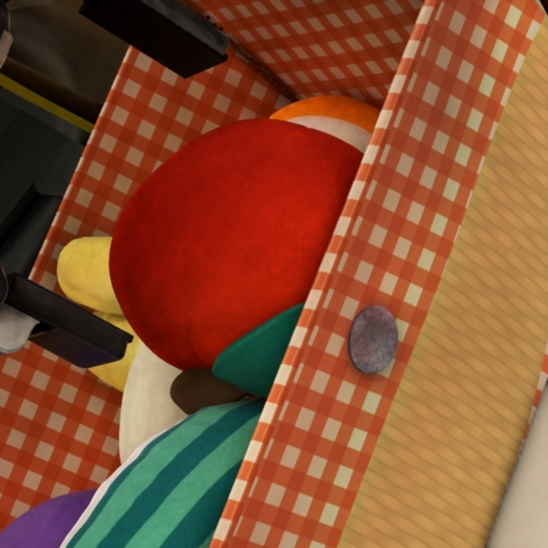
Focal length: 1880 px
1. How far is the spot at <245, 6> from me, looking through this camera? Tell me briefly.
Roughly 64.3 centimetres.
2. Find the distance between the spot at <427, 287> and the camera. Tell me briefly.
Estimated at 51.6 centimetres.
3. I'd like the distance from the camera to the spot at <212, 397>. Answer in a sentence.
It's roughly 52.2 centimetres from the lens.
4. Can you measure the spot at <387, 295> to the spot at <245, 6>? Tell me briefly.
17.4 centimetres
